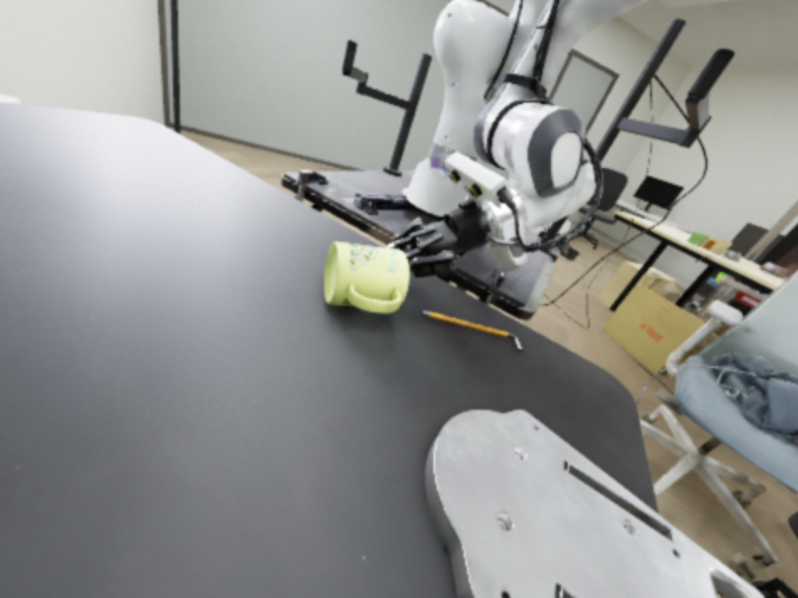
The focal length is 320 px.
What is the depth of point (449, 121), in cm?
67.8
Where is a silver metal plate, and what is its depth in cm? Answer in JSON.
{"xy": [555, 577], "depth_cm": 22.3}
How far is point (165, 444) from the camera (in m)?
0.236
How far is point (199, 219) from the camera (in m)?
0.522
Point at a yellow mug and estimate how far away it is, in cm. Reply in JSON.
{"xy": [387, 283], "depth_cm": 41.5}
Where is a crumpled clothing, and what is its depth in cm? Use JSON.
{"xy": [753, 375], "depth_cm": 111.3}
